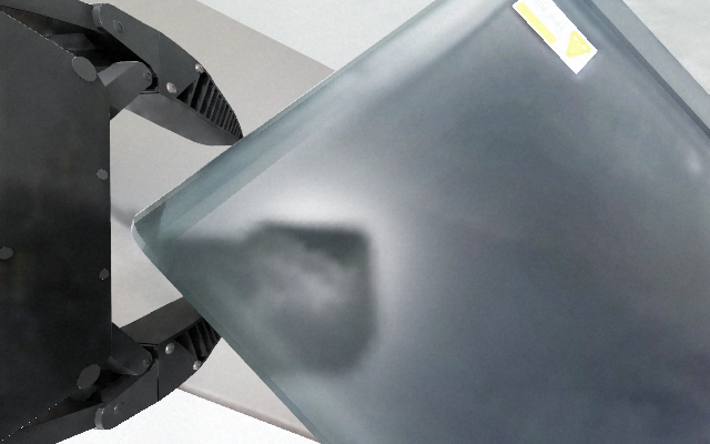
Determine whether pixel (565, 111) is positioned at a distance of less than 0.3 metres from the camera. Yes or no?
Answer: yes
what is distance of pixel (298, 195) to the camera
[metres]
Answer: 0.099 metres
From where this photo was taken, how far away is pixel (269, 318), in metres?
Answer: 0.091 metres
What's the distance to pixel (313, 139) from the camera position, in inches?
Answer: 4.1 inches
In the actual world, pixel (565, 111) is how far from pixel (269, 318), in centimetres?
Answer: 16.3 centimetres
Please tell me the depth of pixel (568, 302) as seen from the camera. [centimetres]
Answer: 11.3 centimetres
